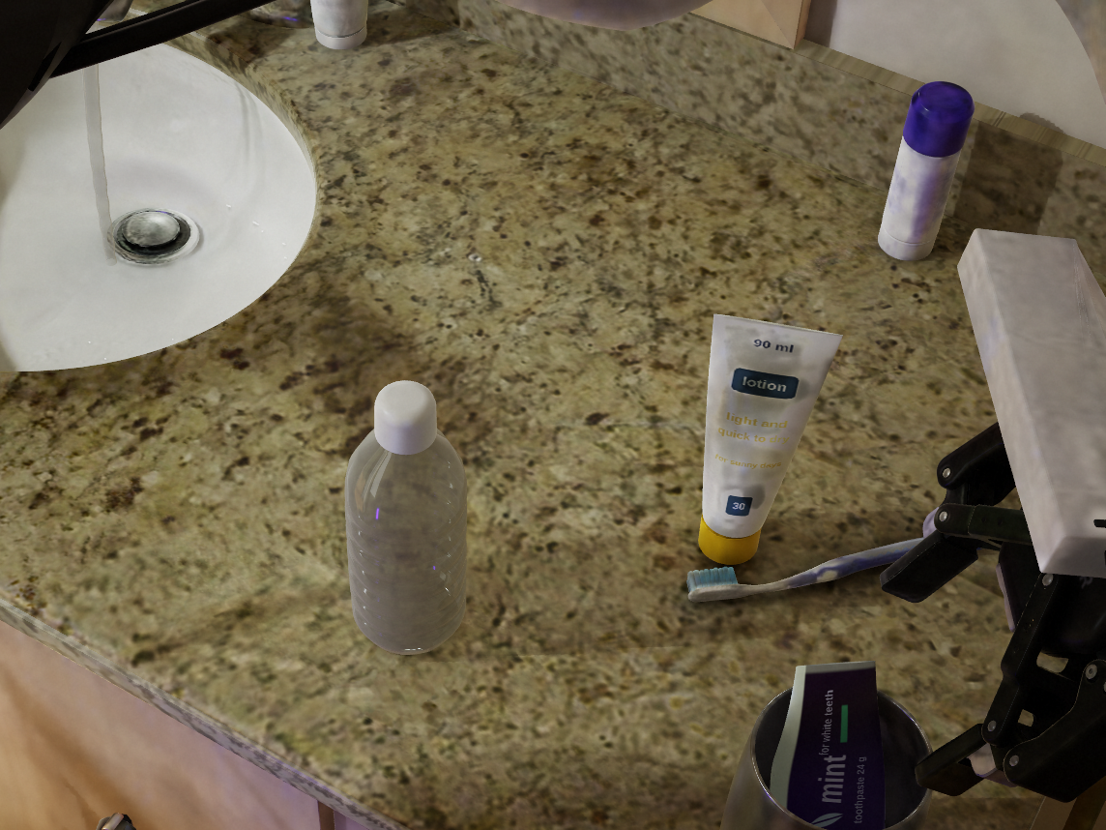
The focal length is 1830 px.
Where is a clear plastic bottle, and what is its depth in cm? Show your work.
Location: (428, 554)
Endpoints: (347, 541), (466, 541)
Apparent size = 466 - 347 = 119 px
Actual size ≈ 5.8 cm
Distance = focal length · actual size / apparent size = 1830 · 5.8 / 119 = 89.2 cm
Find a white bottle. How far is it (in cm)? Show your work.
Location: (907, 218)
Endpoints: (888, 193), (945, 208)
Apparent size = √((945 - 888)² + (208 - 193)²) = 59 px
Actual size ≈ 3.5 cm
Distance = focal length · actual size / apparent size = 1830 · 3.5 / 59 = 108.6 cm
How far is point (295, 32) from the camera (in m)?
1.277
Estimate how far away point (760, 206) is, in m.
1.167
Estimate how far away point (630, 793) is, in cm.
88.4
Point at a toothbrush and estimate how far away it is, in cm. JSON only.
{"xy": [697, 581], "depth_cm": 95.6}
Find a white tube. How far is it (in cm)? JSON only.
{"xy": [765, 421], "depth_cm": 90.2}
